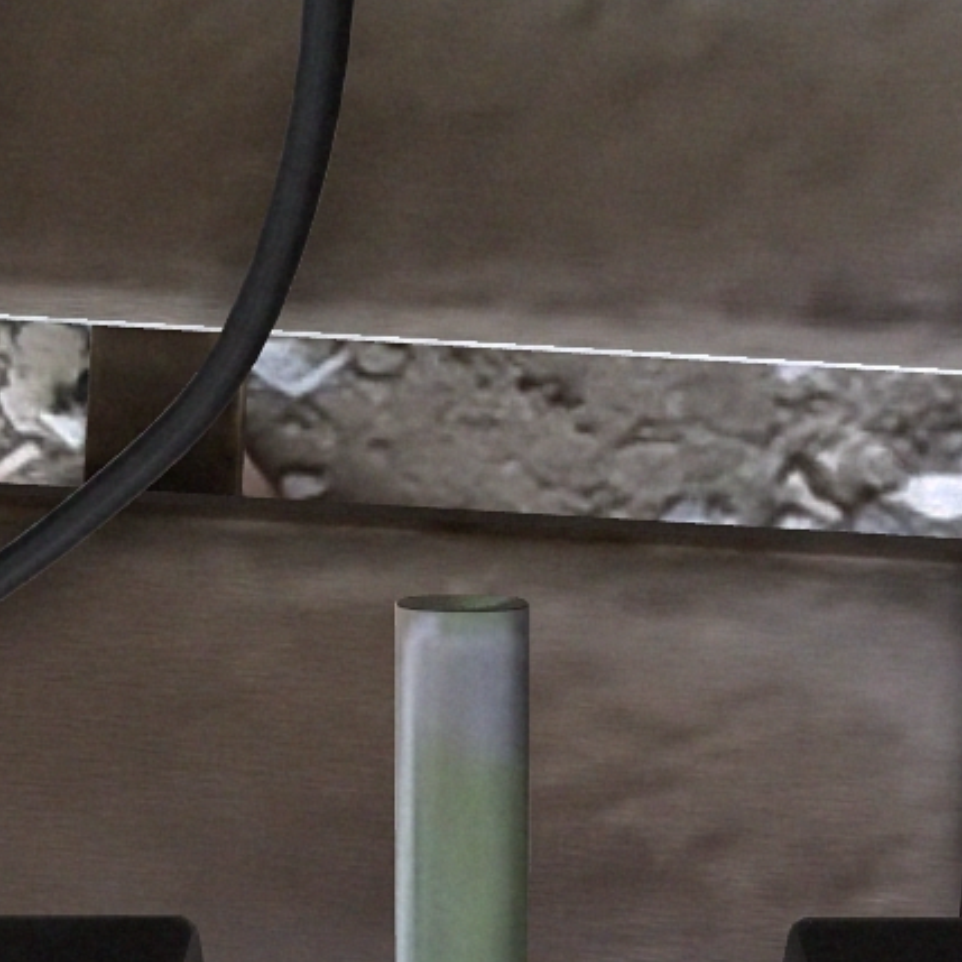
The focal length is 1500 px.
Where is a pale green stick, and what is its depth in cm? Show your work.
Position in the image: (474, 718)
Opposite edges: (394, 898), (528, 898)
Size in pixels = 528 - 394 = 134 px
Real size ≈ 1.3 cm
Distance from the camera = focal length · real size / size in pixels = 1500 · 1.3 / 134 = 14.6 cm
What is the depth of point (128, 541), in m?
0.215
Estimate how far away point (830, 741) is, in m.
0.211
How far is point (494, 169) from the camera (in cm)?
20.7
